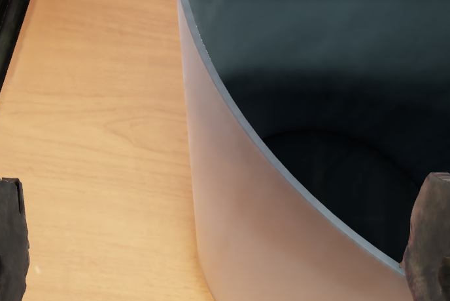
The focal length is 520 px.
**Question:** Relative to the gripper's current aim, how far over and up or down is point column 180, row 29, in centimeters? Format: JSON Use signs: + is right and down.
**Answer:** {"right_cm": -0.8, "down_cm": -1.7}

**Question:** Figure out whether point column 430, row 158 lies left or right of the hand. Format: JSON
**Answer:** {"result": "right"}

**Question:** Is point column 428, row 46 leftwards compared to the claw? Format: JSON
**Answer:** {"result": false}

**Question:** Depth reading at point column 430, row 158, in centimeters? Format: JSON
**Answer:** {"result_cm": 39.2}

